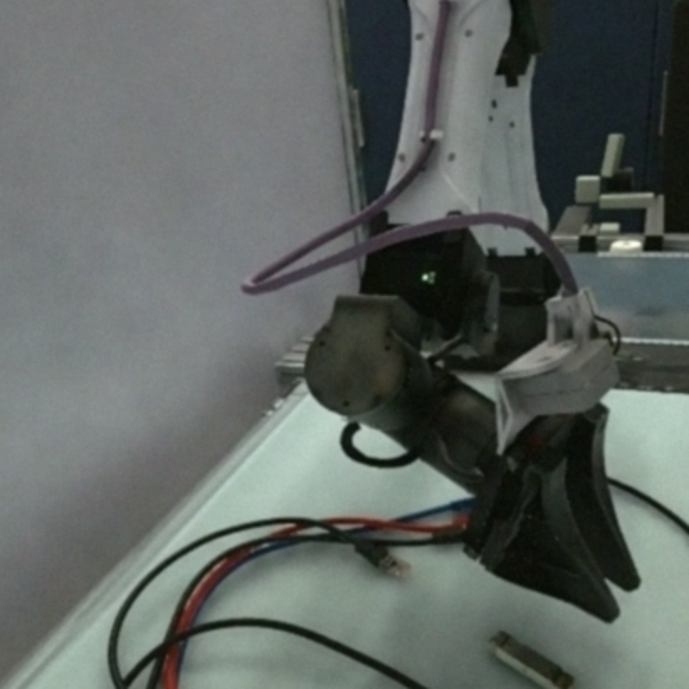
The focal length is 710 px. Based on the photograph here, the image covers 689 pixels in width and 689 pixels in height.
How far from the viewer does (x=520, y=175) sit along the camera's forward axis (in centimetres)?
65.1

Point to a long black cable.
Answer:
(130, 678)

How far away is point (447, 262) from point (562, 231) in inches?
37.36

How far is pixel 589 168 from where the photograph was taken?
2.079 metres

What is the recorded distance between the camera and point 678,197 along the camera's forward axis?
1874 mm

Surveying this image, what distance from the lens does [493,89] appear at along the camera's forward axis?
0.594 m

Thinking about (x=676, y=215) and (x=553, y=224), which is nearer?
(x=676, y=215)

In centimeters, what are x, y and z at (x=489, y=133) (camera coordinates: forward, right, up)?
(62.5, 12.8, 18.2)

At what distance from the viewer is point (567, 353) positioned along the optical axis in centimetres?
34.5

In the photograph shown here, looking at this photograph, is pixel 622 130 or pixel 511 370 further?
pixel 622 130

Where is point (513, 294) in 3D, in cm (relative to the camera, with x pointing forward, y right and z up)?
(78.3, 18.9, 5.5)

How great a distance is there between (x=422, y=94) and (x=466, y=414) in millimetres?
216

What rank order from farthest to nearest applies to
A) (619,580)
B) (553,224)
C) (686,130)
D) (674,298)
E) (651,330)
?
(553,224), (686,130), (674,298), (651,330), (619,580)

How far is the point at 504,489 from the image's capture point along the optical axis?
15.66 inches

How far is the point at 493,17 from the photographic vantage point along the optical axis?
49.1 cm

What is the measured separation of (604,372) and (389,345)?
0.112 metres

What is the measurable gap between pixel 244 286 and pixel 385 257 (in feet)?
0.366

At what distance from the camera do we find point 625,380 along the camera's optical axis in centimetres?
75.5
